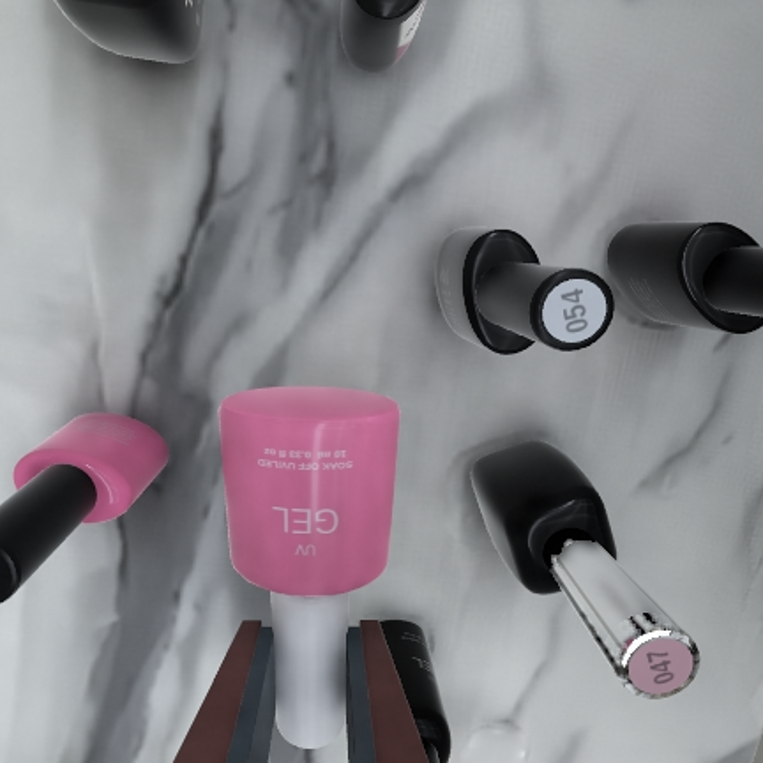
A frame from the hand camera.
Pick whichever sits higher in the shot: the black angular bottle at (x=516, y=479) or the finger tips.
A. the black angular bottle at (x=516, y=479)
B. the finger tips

A

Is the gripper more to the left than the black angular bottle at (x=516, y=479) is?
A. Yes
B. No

A

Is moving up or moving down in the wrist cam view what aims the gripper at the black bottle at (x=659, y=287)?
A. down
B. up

B

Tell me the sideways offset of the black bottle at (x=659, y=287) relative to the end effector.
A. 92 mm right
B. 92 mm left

A

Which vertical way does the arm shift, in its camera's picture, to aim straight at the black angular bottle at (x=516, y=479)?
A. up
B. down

A

